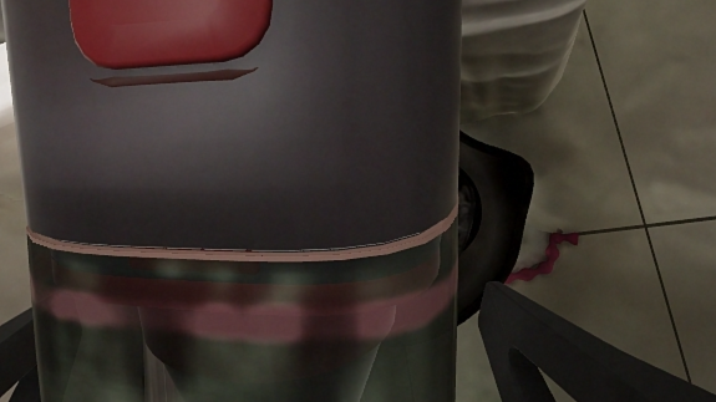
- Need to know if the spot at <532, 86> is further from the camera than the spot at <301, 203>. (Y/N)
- Y
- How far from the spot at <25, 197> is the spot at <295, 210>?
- 0.05 meters
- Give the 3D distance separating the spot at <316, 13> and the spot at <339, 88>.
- 0.01 meters
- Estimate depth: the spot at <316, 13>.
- 0.06 meters
